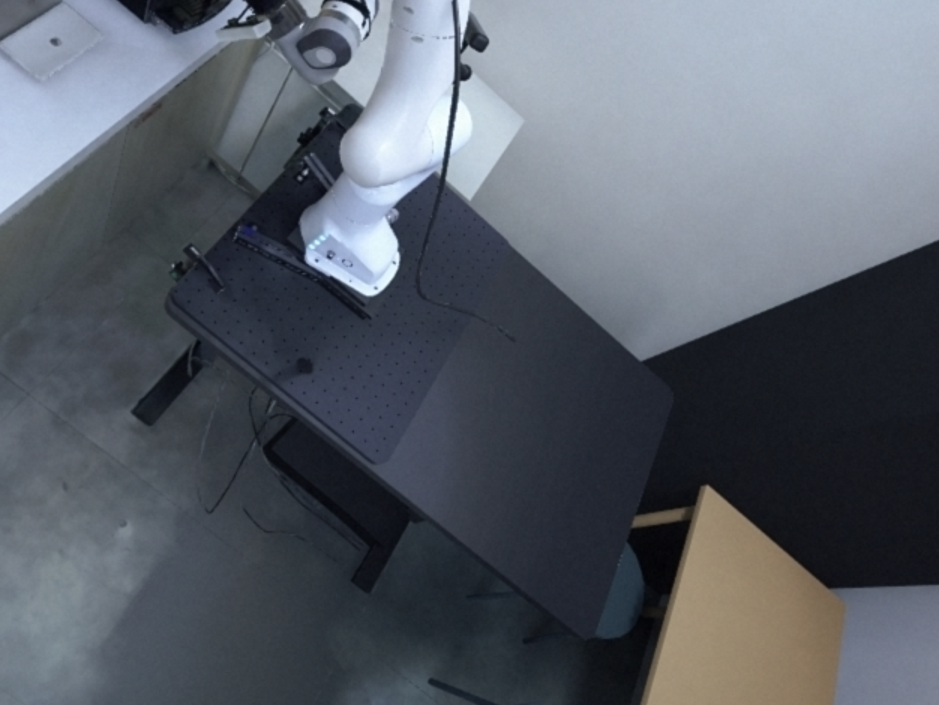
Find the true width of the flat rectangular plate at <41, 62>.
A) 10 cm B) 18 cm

A) 10 cm

